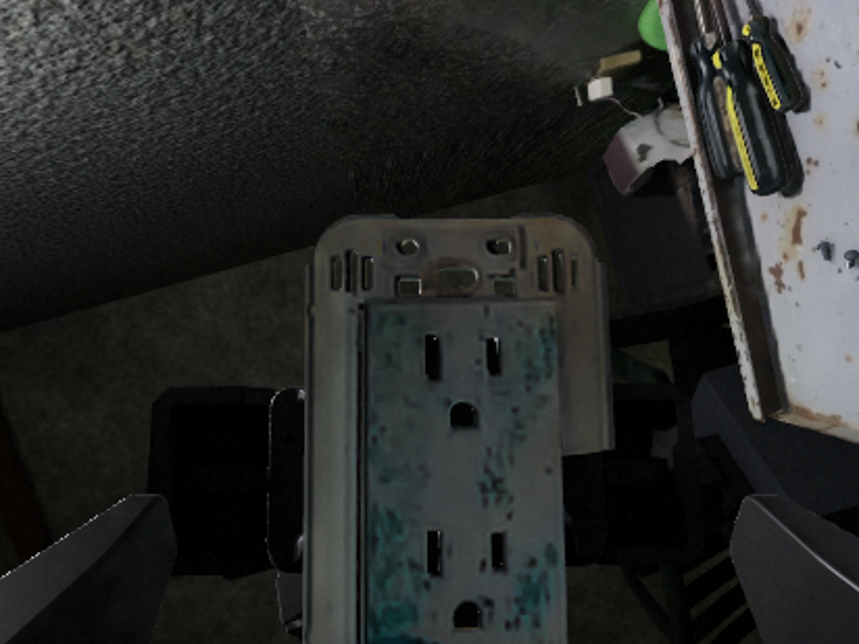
1. vertical distance from gripper axis to the large black yellow screwdriver at (743,105) (gripper frame) in mm? Use a full sentence.
The gripper's vertical error to the large black yellow screwdriver at (743,105), expressed in its own frame, is 38 millimetres up.
2. What's the left-right and up-down distance between where the gripper is pointing and the small black yellow screwdriver at (778,82) in mm? Use a full sentence.
In the wrist camera view, aligning the jaws with the small black yellow screwdriver at (778,82) takes a move of 191 millimetres to the right and 50 millimetres up.
3. Operator check: the large black yellow screwdriver at (743,105) left or right of TCP? Use a full sentence.
To center on the large black yellow screwdriver at (743,105), the arm must translate right.
4. State whether the surface at (384,463) appears left or right of the gripper. Use a full sentence.
To reach the surface at (384,463), the hand has to go left.
5. Please estimate how far the outlet at (488,417) lies ahead of the gripper tips along its pointing axis. [mm] Use a full sentence.
In the gripper's forward direction, the gap from the tips to the outlet at (488,417) measures 41 millimetres.
6. how far is the large black yellow screwdriver at (743,105) in front of gripper along the direction its pointing
[mm] Use a full sentence.
In the pointing direction, the distance still to close between the jaws and the large black yellow screwdriver at (743,105) is 311 millimetres.
7. With 200 millimetres more along my pointing direction, would I still be short of the small black yellow screwdriver at (778,82)?
yes
